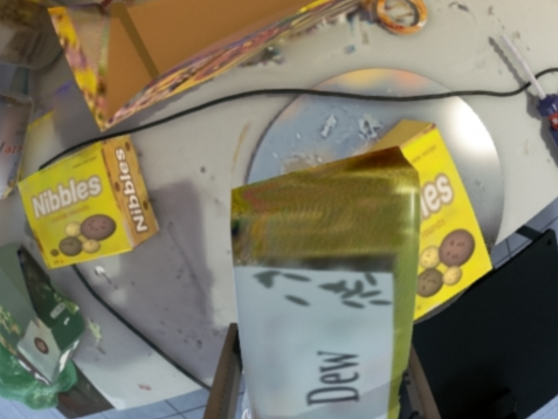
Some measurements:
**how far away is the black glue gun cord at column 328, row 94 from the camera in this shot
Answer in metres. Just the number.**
0.232

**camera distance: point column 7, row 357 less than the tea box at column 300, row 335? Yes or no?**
no

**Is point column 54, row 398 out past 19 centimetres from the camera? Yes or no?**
yes

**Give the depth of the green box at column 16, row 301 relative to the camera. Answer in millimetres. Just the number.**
250

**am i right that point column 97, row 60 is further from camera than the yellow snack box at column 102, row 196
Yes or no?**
no

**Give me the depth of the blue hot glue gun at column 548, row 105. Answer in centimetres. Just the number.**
20.0

